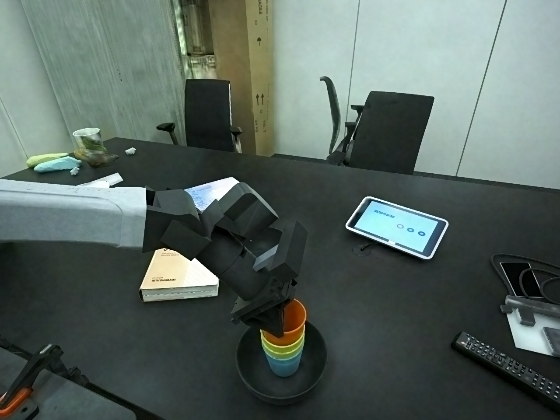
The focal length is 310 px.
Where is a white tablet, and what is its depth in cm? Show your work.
Position in the image: (407, 222)
Edges: (356, 209), (440, 242)
Span in pixels = √((440 - 356)² + (242 - 209)²) = 90 px
Physical span ≈ 26.6 cm
Distance from the camera = focal length · physical span / span in pixels = 310 · 26.6 / 90 = 91.6 cm
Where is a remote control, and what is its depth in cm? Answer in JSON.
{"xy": [518, 378], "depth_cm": 56.5}
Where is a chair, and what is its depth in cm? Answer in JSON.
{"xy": [239, 131], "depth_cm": 216.4}
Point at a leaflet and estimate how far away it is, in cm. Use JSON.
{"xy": [523, 332], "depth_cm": 67.1}
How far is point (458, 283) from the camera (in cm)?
80.5
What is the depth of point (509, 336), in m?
0.665
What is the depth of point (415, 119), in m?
1.693
